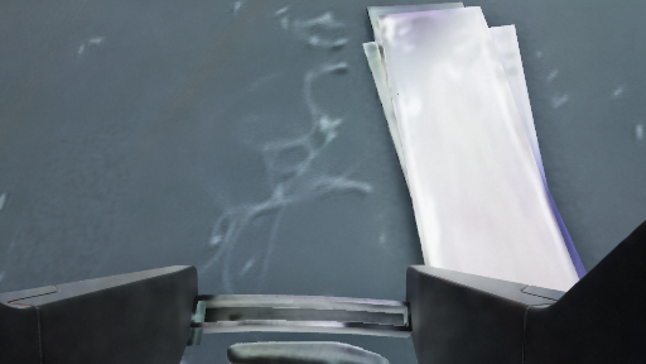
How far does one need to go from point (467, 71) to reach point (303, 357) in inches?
5.76

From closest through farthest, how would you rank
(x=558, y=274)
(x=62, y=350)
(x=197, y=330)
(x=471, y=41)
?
(x=62, y=350) < (x=197, y=330) < (x=558, y=274) < (x=471, y=41)

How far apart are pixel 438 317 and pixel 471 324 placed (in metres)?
0.013

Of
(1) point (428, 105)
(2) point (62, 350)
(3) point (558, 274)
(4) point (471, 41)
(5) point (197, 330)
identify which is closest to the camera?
(2) point (62, 350)

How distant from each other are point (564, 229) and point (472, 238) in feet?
0.106

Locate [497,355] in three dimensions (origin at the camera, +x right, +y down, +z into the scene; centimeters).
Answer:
(2.2, 2.2, 6.1)

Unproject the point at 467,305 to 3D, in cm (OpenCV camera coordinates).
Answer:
(2.1, 1.8, 7.0)

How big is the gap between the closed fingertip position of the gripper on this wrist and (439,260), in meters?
0.066

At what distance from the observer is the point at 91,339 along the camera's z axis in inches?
2.54

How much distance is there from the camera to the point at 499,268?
0.153 meters

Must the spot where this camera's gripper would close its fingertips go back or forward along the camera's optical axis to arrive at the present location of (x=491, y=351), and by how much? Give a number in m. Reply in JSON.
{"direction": "back", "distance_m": 0.043}

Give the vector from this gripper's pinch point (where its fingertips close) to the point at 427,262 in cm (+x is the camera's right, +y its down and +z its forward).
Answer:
(4.0, 0.1, 4.9)

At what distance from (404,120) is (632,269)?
0.498ft

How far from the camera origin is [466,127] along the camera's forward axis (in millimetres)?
185

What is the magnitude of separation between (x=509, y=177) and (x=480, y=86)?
0.045 m

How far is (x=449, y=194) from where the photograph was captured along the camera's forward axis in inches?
6.66

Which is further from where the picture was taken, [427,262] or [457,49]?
[457,49]

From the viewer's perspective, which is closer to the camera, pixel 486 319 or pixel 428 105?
pixel 486 319

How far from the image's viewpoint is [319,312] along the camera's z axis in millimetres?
105

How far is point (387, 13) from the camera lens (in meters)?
0.230

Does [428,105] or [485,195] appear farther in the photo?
[428,105]

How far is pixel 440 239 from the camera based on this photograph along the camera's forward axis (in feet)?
0.523

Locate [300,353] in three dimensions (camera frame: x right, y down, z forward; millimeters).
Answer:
(-5, 35, 99)

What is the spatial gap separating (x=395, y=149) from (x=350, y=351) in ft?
0.334

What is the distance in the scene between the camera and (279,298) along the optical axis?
0.331 ft

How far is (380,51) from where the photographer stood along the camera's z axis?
21.4cm

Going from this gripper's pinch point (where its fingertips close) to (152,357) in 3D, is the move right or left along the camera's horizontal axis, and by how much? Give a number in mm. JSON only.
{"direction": "left", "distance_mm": 22}
